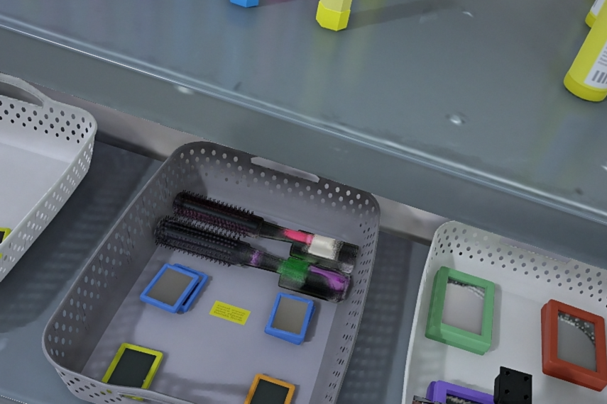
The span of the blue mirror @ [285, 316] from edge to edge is 0.04 m.
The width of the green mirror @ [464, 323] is 0.07 m.
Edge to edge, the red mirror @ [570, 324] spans 0.08 m.
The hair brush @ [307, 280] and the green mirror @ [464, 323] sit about 0.19 m from each other.
